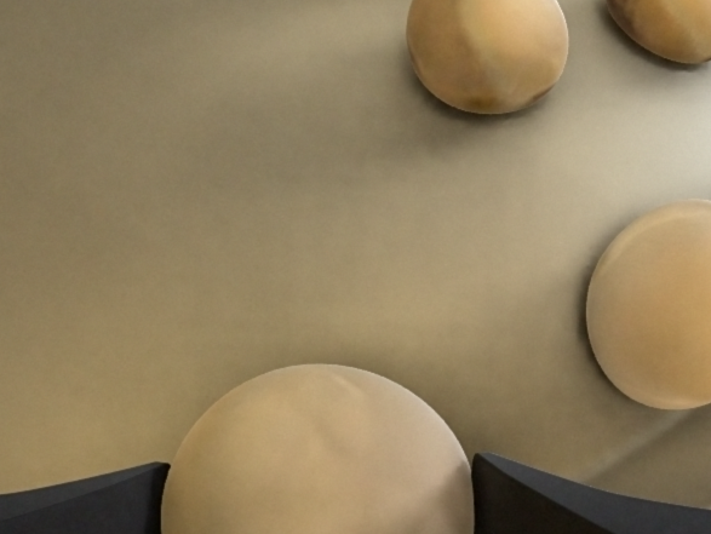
Q1. whats closer to the camera pixel (471,73) or pixel (7,128)
A1. pixel (471,73)

Q2. What's the distance from my viewpoint to pixel (465,41)? I need it in cm. Number only.
A2. 11.7

Q3. Pixel (7,128) and pixel (681,99): distance? I need it in cm. Number only.
A3. 25.8

